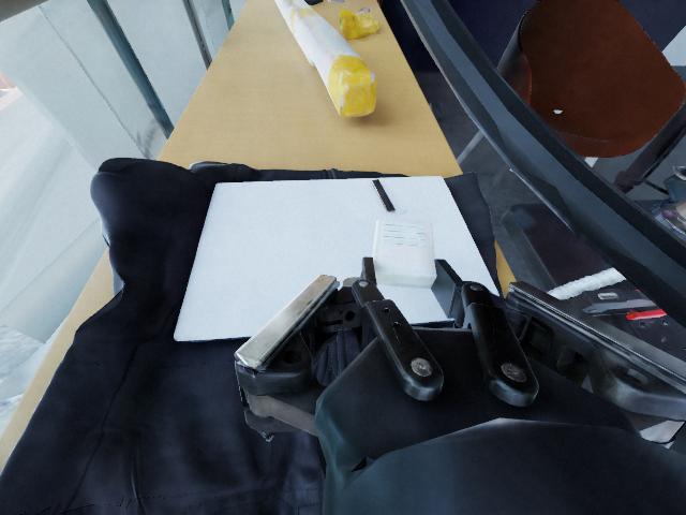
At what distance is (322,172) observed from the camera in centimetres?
35.1

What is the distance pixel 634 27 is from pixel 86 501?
189.4cm

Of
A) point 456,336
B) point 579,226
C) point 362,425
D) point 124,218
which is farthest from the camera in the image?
point 124,218

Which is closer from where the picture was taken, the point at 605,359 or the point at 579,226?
the point at 579,226

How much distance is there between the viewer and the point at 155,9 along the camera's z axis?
0.538 metres

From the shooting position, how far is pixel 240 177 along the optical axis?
33.4 cm

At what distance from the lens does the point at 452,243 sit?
0.904ft

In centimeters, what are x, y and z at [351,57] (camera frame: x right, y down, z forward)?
(1.3, -32.8, 40.6)

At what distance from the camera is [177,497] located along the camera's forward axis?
0.152m

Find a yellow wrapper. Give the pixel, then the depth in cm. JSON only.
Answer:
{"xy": [357, 25], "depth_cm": 70.0}

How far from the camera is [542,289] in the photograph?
292 mm

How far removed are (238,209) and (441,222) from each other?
0.240 meters

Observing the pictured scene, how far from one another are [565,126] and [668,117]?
12.36 inches

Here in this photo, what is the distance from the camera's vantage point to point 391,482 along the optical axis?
0.038 m

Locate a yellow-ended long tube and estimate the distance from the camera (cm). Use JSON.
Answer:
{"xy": [328, 55], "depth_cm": 41.6}

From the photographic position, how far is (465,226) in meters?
0.289

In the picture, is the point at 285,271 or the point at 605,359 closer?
the point at 605,359

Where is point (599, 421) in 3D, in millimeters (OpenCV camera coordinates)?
(65, 42, 63)

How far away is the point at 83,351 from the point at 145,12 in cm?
74.5
